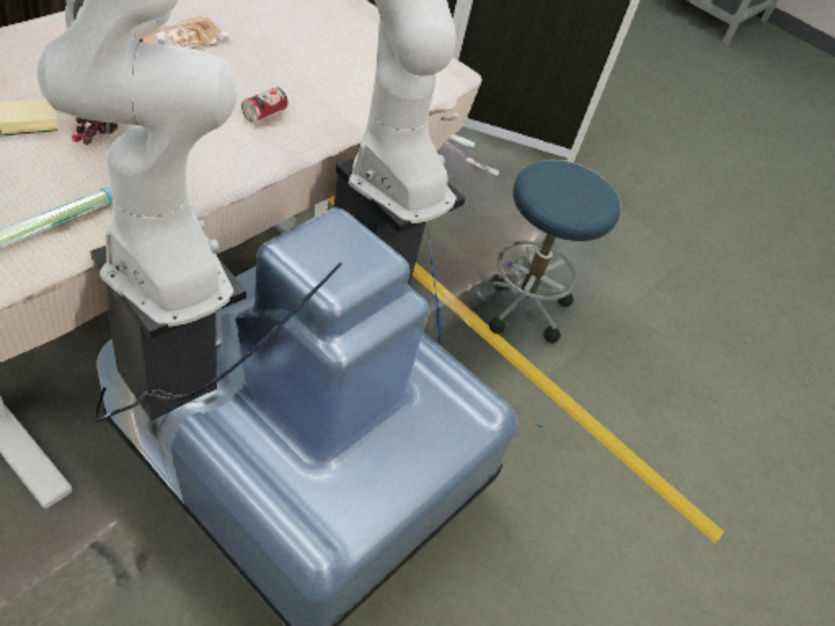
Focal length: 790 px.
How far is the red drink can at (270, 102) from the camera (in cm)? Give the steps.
True size: about 9.7 cm
Opposite edges: (243, 113), (286, 96)
Size in the image = sqrt((286 - 243)^2 + (113 - 96)^2) = 46 px
Depth = focal length * true size / size in the image = 790 * 9.7 / 46 = 166.6 cm
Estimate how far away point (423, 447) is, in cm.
159.7
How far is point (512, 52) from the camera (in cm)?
268.3
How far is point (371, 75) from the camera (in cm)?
182.3
